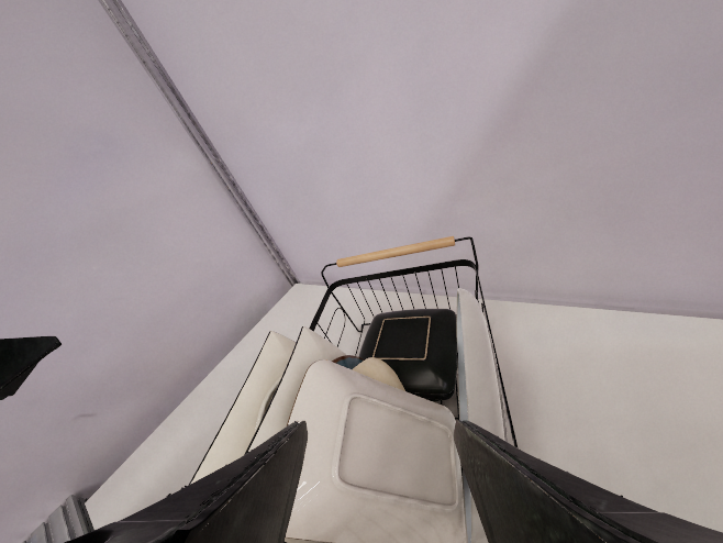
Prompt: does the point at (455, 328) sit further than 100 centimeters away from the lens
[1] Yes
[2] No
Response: [2]

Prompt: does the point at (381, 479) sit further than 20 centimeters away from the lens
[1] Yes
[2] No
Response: [1]

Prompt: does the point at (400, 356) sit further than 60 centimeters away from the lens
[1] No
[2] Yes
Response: [1]

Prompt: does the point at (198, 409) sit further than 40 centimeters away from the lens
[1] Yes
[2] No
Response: [1]

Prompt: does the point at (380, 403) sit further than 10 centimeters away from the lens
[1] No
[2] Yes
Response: [2]

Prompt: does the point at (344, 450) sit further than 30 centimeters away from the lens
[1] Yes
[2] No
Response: [2]

